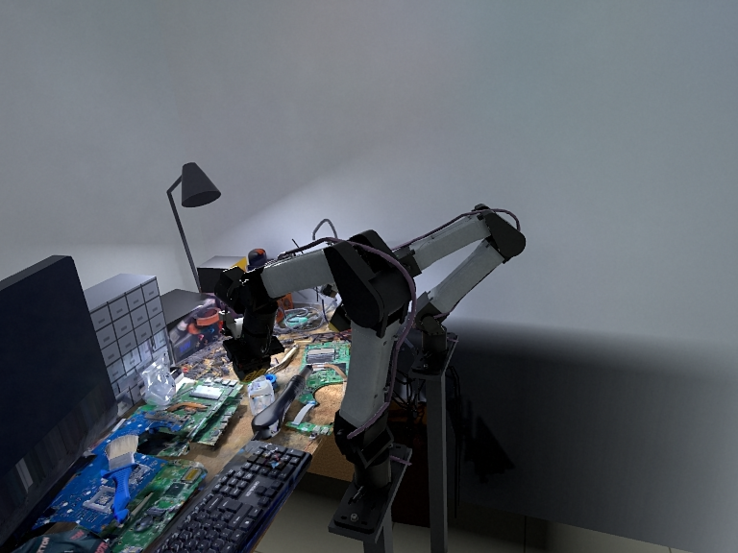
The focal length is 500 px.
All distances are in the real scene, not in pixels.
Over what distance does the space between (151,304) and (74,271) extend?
1.053ft

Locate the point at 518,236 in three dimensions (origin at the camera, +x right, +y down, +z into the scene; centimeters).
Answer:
(33.6, -9.0, 111.3)

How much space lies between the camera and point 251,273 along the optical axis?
82.6cm

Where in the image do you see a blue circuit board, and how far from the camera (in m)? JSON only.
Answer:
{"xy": [79, 500], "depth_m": 0.831}

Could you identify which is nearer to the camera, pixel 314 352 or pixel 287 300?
pixel 314 352

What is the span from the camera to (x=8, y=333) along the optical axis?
719mm

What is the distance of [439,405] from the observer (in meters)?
1.29

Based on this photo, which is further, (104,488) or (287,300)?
(287,300)

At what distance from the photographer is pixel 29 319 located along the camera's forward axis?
2.491 ft

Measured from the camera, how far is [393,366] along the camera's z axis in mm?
746

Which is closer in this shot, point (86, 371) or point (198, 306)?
point (86, 371)

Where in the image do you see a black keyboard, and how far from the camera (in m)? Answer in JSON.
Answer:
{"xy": [244, 482], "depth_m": 0.853}

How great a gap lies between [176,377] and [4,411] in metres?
0.48

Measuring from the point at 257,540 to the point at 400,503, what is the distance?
3.088 feet

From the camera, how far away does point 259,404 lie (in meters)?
1.07

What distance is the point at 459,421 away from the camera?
5.142 ft

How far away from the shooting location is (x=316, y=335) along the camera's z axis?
1.38m

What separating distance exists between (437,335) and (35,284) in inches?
32.59

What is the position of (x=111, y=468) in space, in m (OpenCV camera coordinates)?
(-0.453, 0.338, 0.873)
